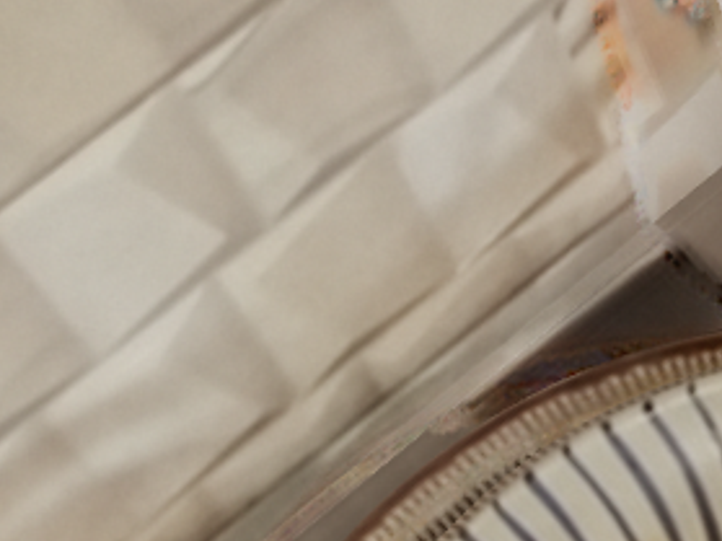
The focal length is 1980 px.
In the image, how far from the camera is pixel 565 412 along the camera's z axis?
52.1 centimetres

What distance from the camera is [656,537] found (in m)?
0.497

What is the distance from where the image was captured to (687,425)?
49.4 centimetres

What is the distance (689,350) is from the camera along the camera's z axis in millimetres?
516

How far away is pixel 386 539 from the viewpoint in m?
0.519

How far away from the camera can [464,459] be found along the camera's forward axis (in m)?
0.524
